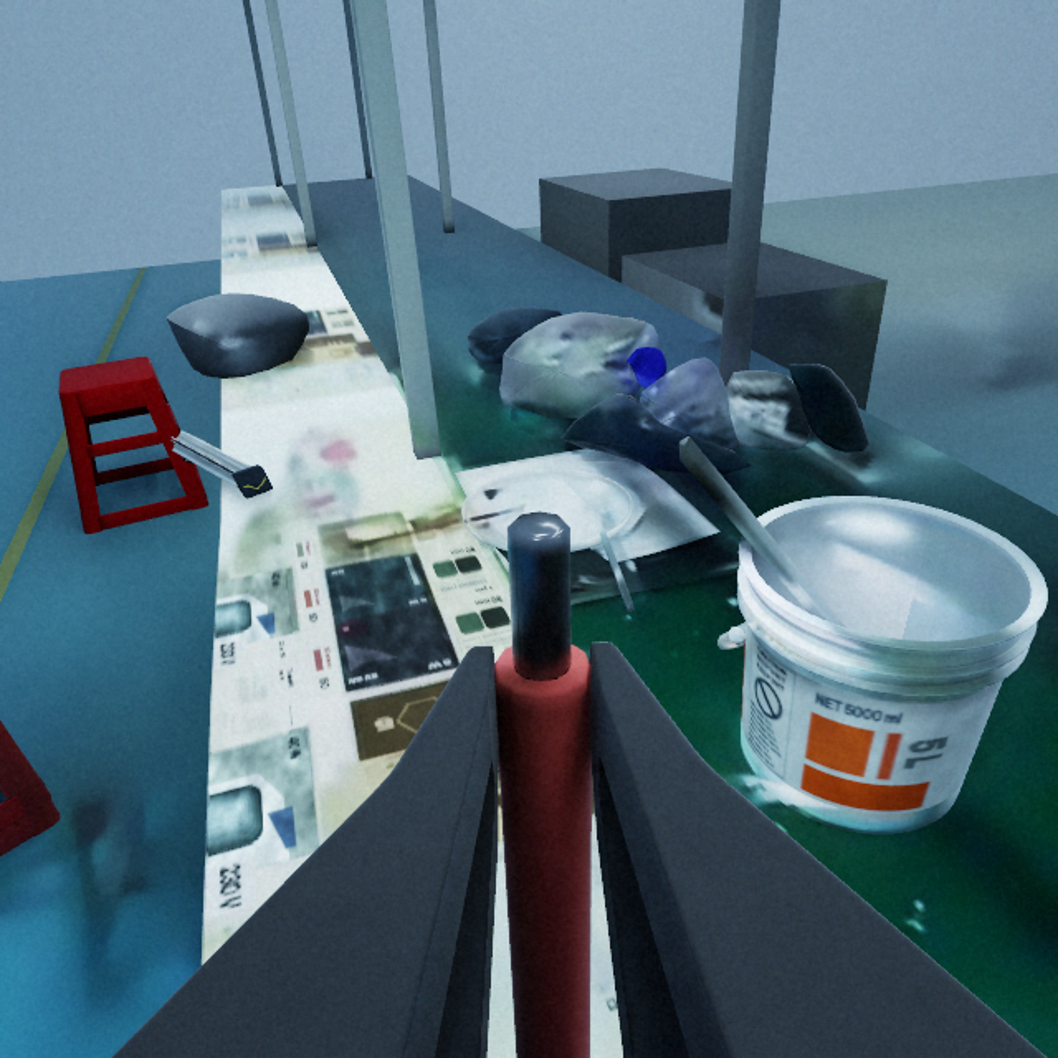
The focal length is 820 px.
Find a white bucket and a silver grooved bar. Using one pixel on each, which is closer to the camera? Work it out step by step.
White bucket: pixel (911, 645), depth ≈ 54.3 cm
Silver grooved bar: pixel (238, 475), depth ≈ 120.0 cm
Depths: 54.3 < 120.0
Answer: white bucket
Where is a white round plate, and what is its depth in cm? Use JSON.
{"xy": [531, 486], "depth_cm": 121.1}
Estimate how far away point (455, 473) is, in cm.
126.6
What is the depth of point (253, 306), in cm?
172.0
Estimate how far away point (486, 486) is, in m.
1.208
